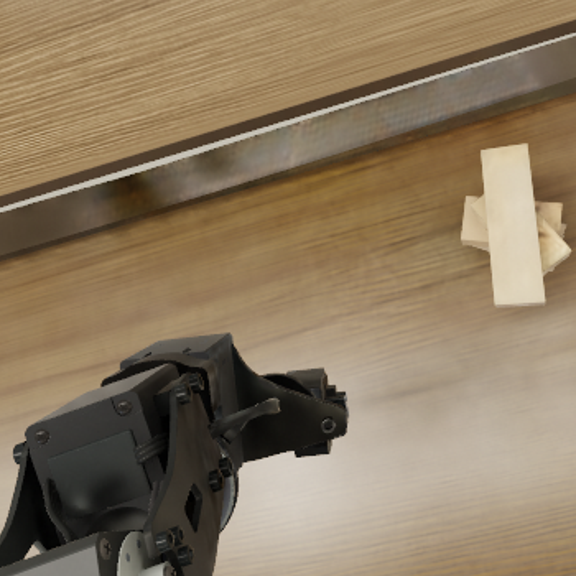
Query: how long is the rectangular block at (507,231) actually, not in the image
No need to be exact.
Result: 10 cm
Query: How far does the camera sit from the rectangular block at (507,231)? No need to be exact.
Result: 42 cm
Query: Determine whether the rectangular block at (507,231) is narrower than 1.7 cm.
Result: nope
